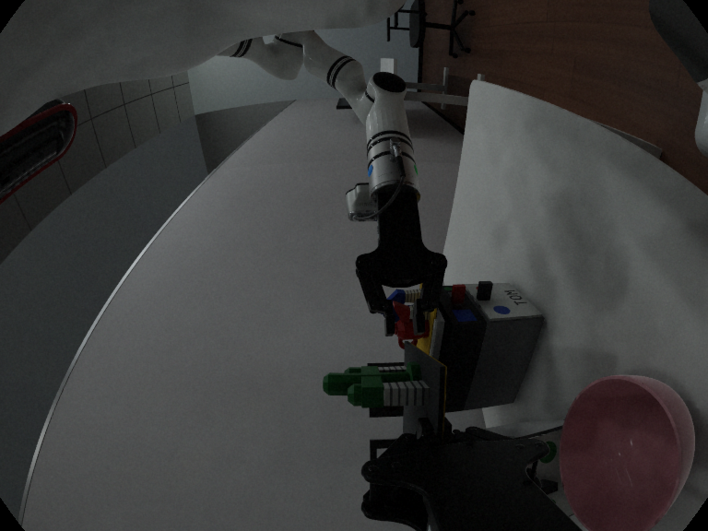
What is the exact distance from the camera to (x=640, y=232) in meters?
0.183

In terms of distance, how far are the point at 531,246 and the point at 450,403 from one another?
0.278 metres

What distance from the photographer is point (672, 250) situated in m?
0.143

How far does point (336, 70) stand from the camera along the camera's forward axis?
0.367m

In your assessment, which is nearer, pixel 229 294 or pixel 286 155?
pixel 229 294

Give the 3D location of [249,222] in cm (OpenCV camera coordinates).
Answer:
(-44.9, -18.4, 118.8)

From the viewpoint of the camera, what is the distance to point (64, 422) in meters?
0.452

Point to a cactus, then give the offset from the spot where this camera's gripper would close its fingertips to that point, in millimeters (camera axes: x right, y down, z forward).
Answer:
(367, 383), offset (-41, -30, 11)

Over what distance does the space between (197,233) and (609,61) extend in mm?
1895

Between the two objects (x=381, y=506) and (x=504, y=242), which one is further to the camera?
(x=504, y=242)

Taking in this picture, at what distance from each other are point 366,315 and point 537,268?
504 millimetres

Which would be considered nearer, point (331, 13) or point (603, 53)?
point (331, 13)

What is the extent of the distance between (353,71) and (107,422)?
3.184 feet

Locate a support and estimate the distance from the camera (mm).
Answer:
[418,390], 167 mm

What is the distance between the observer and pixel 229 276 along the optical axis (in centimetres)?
93.1

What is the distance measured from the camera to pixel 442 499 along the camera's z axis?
3.02 inches

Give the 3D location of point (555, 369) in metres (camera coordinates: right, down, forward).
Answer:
(0.279, 0.144, 0.319)

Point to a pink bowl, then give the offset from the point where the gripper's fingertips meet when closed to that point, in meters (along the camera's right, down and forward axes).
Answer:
(614, 421), offset (0.210, 0.050, 0.010)

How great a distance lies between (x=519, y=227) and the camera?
434 millimetres

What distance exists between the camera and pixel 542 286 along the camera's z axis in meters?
0.368
